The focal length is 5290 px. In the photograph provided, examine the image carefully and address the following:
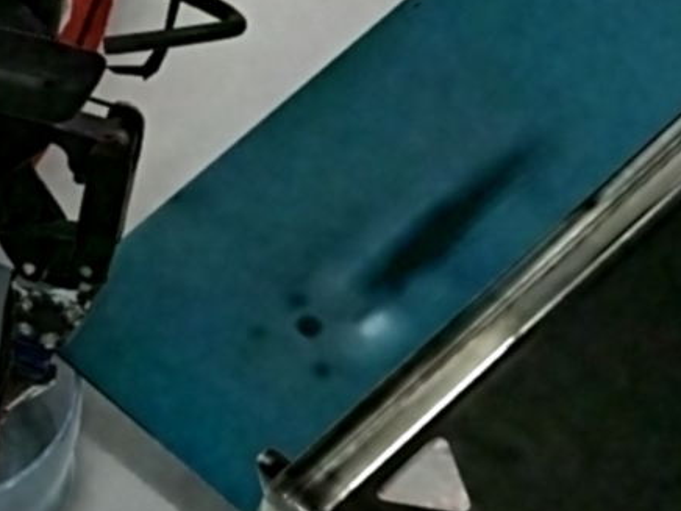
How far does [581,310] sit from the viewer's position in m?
1.657

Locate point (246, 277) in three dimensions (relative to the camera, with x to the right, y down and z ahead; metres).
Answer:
(-0.033, 0.008, 1.839)

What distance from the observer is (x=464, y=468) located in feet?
5.311

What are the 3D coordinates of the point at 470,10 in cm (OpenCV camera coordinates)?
(4.7, -8.8, 191.4)

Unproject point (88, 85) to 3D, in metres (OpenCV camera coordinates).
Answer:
(-0.077, -0.052, 1.613)

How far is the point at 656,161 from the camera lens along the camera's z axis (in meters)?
1.692

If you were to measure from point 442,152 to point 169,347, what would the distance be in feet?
0.431

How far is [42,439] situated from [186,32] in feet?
0.909

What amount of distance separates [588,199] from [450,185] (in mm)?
195

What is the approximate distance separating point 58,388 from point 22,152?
153mm

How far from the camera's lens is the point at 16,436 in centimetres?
186.0

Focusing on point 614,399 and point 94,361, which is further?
point 94,361

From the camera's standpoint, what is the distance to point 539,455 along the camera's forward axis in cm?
162.3

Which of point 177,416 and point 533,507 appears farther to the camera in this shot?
point 177,416

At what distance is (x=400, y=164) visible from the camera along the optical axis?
1.874 metres

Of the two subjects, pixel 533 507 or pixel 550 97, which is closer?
pixel 533 507

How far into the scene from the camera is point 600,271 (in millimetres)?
1666

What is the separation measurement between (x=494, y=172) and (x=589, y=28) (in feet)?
0.244

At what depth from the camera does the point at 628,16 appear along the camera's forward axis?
1922 millimetres

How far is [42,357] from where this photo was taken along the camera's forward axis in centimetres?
177.9

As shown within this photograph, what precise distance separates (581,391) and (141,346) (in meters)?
0.230
